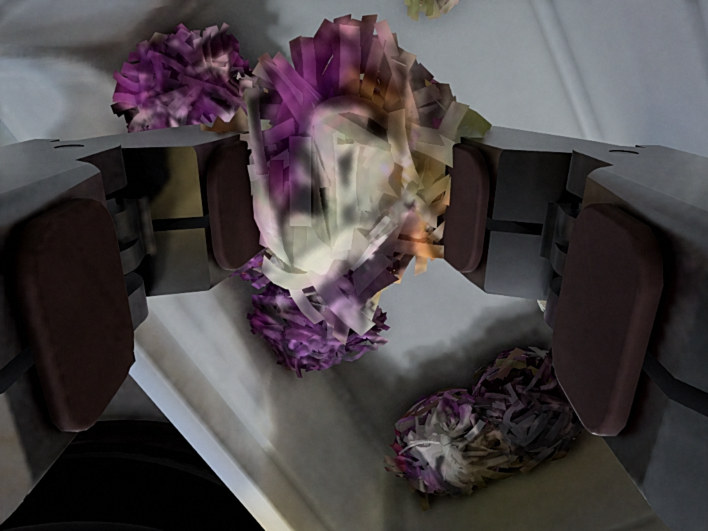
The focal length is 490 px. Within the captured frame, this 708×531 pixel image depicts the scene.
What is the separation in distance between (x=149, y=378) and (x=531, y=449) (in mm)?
233

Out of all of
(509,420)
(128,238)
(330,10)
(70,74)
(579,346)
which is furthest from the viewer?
(509,420)

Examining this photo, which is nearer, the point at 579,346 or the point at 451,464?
the point at 579,346

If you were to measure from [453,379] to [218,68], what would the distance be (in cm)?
25.0

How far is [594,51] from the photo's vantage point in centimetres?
24.7

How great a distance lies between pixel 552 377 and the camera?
1.004 feet

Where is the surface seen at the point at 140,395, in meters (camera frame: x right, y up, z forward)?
(-0.155, -0.094, 0.360)

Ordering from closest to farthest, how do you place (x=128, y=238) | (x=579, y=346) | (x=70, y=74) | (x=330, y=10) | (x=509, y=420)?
1. (x=579, y=346)
2. (x=128, y=238)
3. (x=70, y=74)
4. (x=330, y=10)
5. (x=509, y=420)

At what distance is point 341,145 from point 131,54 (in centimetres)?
17.9

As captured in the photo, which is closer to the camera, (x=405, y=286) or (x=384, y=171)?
(x=384, y=171)

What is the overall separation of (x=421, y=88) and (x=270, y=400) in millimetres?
208

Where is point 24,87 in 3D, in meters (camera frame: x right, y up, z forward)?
(-0.143, 0.077, 0.214)

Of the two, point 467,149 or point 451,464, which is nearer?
point 467,149

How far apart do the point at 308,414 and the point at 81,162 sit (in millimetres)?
255

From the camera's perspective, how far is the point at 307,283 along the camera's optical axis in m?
0.131

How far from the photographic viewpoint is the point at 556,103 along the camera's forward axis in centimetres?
28.2

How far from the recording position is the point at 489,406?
0.307 meters

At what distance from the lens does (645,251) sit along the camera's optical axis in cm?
5.6

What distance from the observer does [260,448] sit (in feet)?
0.856

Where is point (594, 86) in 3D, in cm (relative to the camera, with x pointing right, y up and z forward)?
(12.8, 9.5, 26.2)

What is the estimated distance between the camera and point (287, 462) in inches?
10.64

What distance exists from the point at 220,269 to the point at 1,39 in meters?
0.164

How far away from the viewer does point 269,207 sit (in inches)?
4.79
